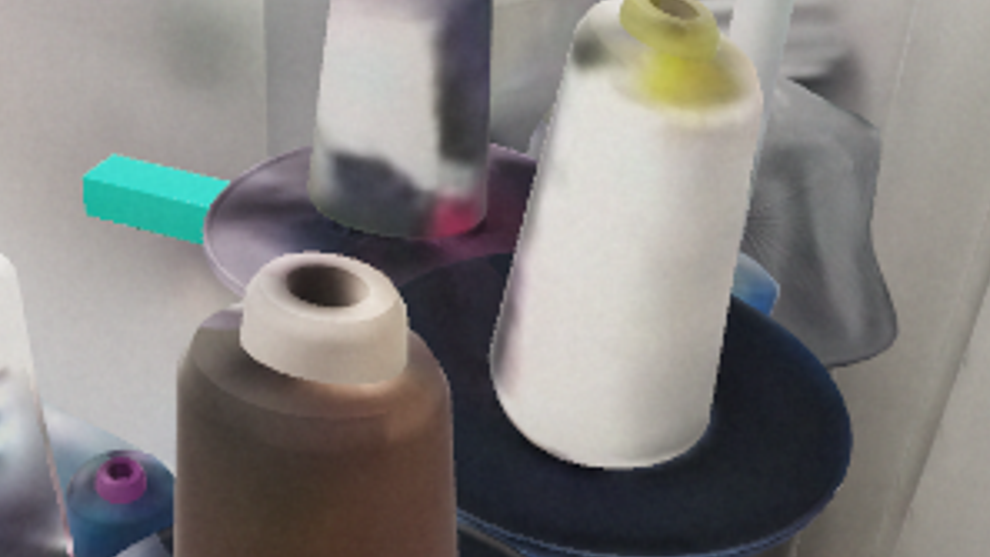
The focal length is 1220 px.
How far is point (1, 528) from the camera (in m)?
0.498
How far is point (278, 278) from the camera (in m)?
0.191
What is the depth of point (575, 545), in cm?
31.1
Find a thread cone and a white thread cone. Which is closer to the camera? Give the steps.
Thread cone: at (415, 175), depth ≈ 44.5 cm
White thread cone: at (581, 391), depth ≈ 32.7 cm
Comparison: 32.7 < 44.5
Closer: white thread cone
